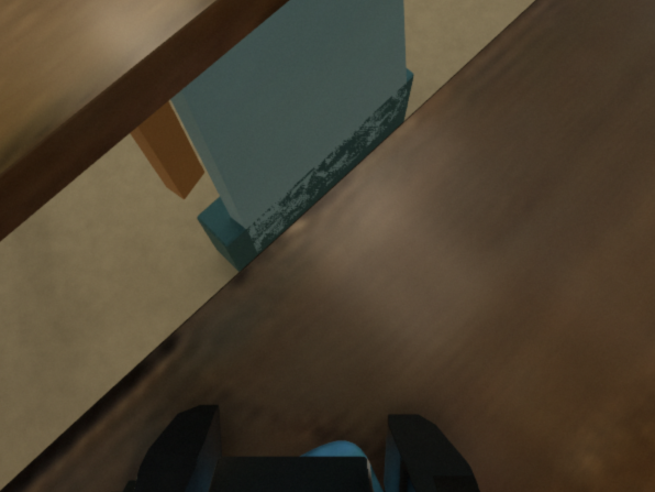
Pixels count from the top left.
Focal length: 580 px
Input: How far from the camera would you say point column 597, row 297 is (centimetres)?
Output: It's roughly 19.9 cm from the lens.
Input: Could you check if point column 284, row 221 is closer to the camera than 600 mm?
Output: No.
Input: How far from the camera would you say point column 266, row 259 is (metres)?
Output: Its depth is about 0.205 m.
